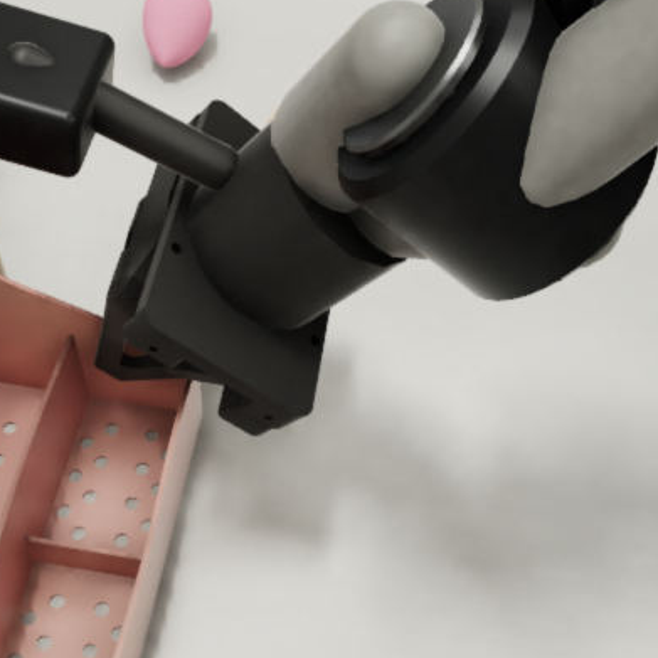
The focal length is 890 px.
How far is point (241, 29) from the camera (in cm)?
53.4
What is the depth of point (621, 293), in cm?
42.9
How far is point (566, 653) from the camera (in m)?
0.33
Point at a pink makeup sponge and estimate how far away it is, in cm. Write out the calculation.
Location: (189, 9)
Endpoints: (143, 21), (212, 21)
Apparent span = 212 - 143 = 69 px
Real span: about 3.9 cm
Distance = focal length * real span / apparent span = 890 * 3.9 / 69 = 50.3 cm
